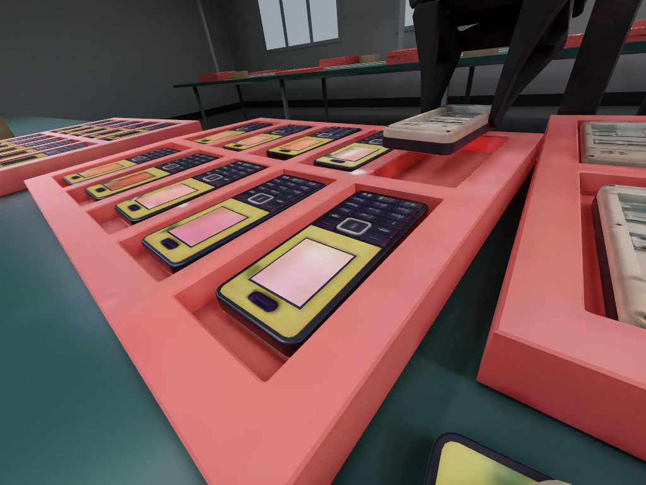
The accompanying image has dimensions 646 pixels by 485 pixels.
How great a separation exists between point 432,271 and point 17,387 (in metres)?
0.180

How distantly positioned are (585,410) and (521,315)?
1.15 inches

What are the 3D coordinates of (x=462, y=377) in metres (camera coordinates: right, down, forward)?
(0.051, 0.050, 0.101)

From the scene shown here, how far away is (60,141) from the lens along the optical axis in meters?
0.490

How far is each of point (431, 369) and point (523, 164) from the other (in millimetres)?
170

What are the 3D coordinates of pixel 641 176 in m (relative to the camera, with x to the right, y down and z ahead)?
(0.179, -0.037, 0.154)

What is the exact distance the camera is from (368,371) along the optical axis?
2.99 inches

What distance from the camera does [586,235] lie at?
139 mm

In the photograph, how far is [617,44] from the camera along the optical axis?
37.9 centimetres

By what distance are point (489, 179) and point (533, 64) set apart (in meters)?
0.110

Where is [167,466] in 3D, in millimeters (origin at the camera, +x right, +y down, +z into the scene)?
(-50, 71, 88)

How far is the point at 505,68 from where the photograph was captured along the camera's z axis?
182 mm

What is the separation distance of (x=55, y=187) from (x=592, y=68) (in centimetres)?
69.6

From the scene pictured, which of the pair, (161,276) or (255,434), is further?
(161,276)

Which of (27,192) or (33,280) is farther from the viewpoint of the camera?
(27,192)

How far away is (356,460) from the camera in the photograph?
0.084 metres

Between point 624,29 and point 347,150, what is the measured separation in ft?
1.467

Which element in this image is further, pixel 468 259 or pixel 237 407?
pixel 468 259

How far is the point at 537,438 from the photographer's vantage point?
0.084 metres

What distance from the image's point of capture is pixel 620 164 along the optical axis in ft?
0.581

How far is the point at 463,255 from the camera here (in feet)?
0.416

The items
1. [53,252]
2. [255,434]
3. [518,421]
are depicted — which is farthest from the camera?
[53,252]

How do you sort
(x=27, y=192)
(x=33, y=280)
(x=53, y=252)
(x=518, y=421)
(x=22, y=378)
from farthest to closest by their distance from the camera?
(x=27, y=192) > (x=53, y=252) > (x=33, y=280) > (x=22, y=378) > (x=518, y=421)
